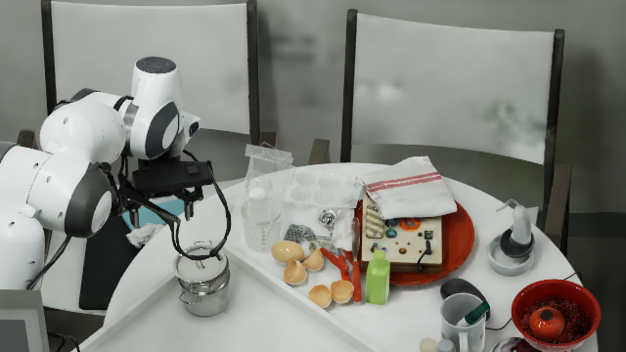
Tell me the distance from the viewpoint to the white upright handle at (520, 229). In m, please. 4.73
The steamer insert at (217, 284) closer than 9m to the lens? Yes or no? Yes.
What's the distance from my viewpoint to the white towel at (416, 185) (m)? 4.84
